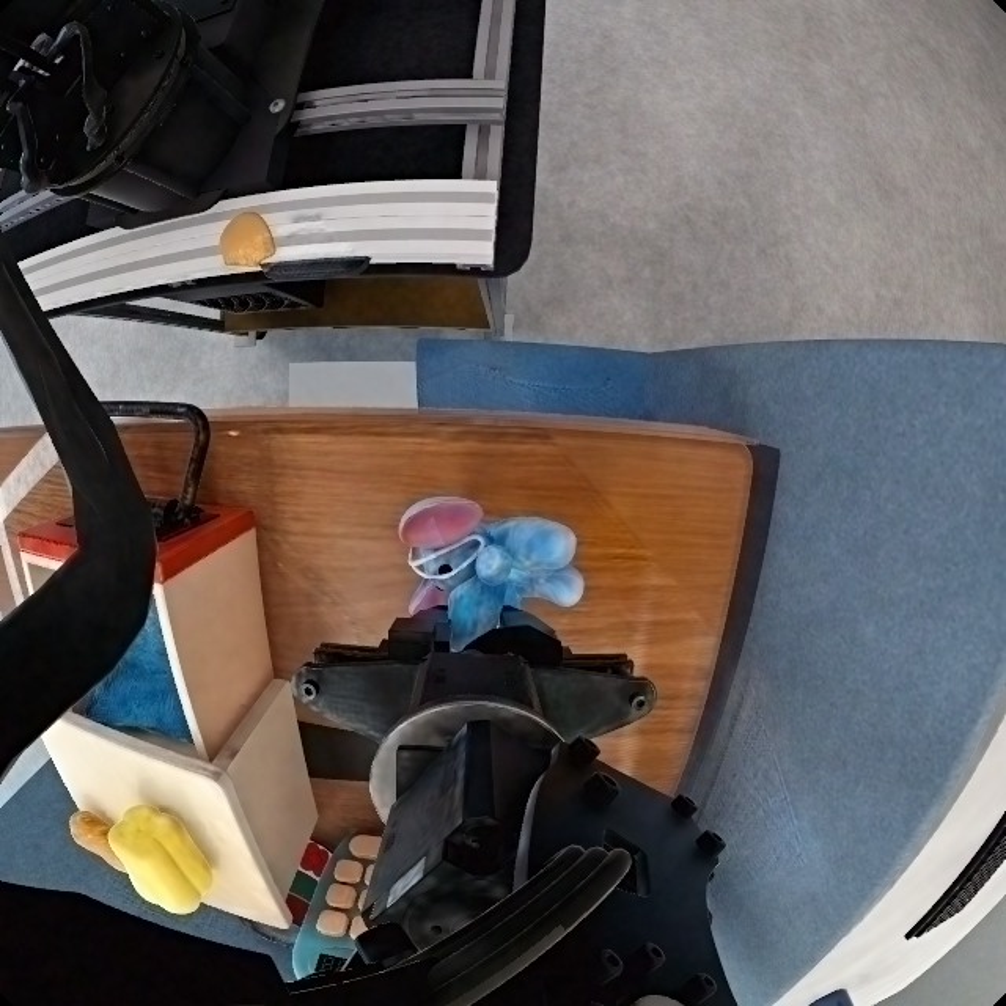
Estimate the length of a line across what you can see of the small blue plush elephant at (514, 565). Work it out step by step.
Real span ≈ 5.4 cm
Edges: (424, 577), (571, 558)
Span in pixels = sqrt((571 - 424)^2 + (577 - 558)^2) = 148 px
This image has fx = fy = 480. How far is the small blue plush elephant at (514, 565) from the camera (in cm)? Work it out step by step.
Depth = focal length * real span / span in pixels = 480 * 5.4 / 148 = 17.5 cm
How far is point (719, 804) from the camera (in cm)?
28.0
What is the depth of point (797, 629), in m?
0.226
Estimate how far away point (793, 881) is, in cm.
19.8
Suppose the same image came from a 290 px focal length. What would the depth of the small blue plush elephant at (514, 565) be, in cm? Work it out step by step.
Depth = focal length * real span / span in pixels = 290 * 5.4 / 148 = 10.6 cm
